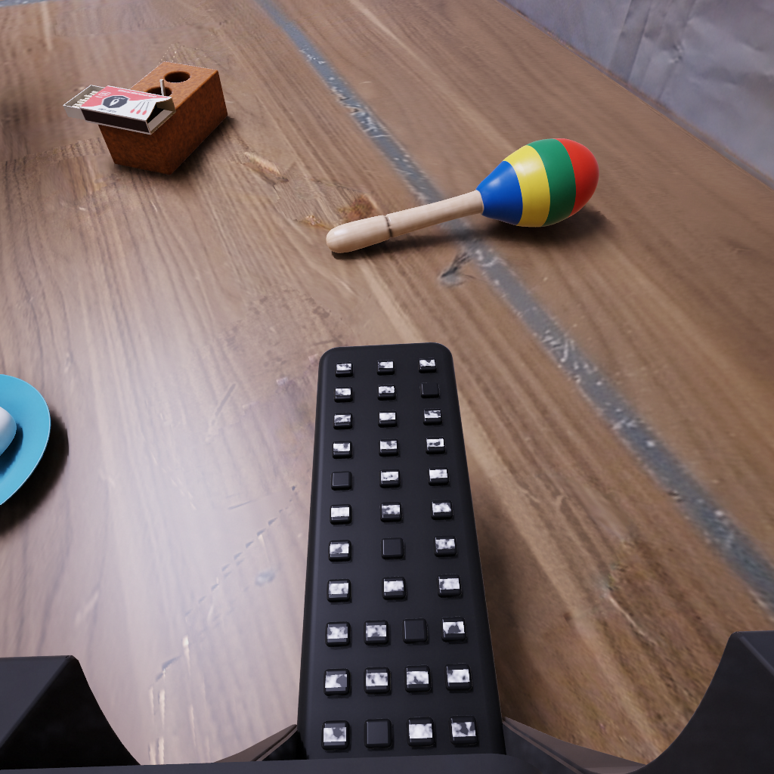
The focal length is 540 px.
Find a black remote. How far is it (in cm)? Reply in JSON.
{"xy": [394, 689], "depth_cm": 13.6}
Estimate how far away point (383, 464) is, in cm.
17.5
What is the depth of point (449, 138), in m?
0.465
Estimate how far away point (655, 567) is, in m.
0.247
